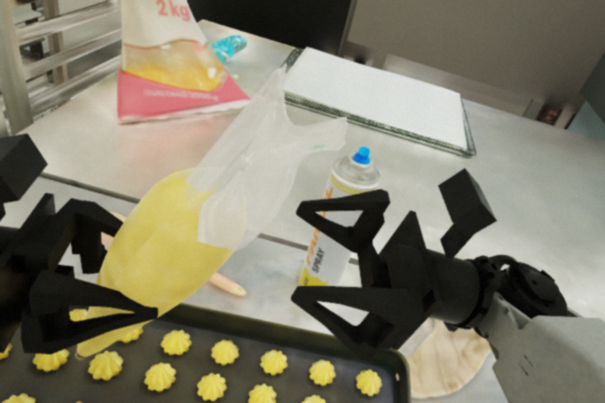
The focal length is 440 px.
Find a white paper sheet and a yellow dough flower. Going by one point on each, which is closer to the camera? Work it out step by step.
White paper sheet: at (420, 117), depth ≈ 127.9 cm
Yellow dough flower: at (365, 378), depth ≈ 57.2 cm
Comparison: 57.2 < 127.9
Answer: yellow dough flower
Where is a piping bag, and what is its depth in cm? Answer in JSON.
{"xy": [189, 227], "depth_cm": 28.2}
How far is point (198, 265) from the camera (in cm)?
29.8
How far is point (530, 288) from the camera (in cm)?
37.6
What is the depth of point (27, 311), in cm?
28.4
